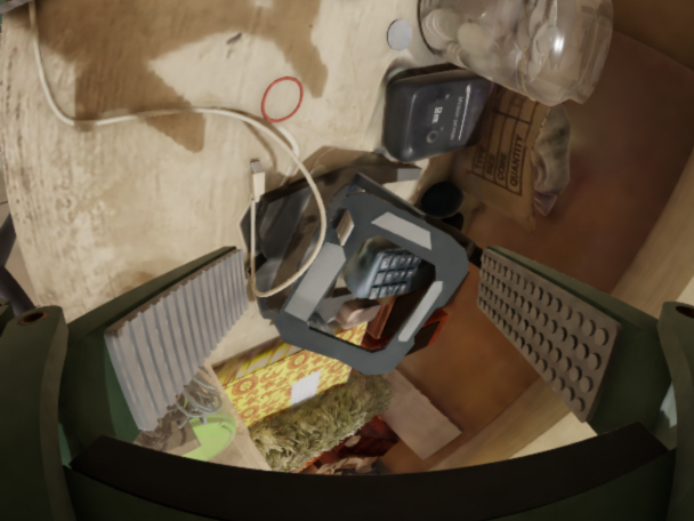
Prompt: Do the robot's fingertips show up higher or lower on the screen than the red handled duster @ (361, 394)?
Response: Higher.

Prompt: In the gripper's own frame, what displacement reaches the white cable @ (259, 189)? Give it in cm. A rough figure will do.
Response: left by 7, up by 3, forward by 10

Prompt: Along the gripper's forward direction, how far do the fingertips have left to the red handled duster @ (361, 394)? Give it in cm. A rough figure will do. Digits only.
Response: 31

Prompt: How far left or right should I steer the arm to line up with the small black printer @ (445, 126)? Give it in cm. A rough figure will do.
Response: right by 8

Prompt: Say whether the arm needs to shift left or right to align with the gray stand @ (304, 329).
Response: left

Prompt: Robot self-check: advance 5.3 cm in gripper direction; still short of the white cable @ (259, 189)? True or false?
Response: True.

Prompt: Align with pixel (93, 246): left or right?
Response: left

